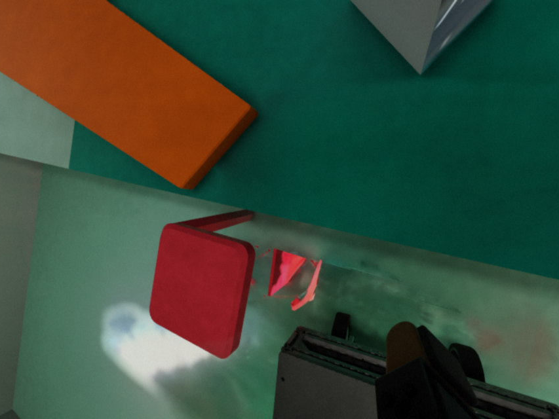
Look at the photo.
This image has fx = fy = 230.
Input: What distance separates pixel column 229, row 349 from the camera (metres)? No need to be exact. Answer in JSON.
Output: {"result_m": 0.49}
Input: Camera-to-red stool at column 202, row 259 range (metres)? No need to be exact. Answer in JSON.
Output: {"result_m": 0.52}
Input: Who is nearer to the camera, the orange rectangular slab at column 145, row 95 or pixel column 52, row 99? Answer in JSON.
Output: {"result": "orange rectangular slab at column 145, row 95"}
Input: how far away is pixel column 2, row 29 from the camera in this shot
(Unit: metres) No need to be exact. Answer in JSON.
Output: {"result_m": 0.34}
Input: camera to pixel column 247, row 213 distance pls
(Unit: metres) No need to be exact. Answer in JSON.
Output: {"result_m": 0.96}
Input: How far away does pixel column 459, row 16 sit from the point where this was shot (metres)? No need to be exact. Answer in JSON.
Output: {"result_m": 0.11}
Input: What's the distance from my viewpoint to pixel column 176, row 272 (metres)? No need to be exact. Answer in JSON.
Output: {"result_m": 0.55}
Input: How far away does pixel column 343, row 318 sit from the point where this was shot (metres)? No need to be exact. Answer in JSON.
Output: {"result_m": 0.75}
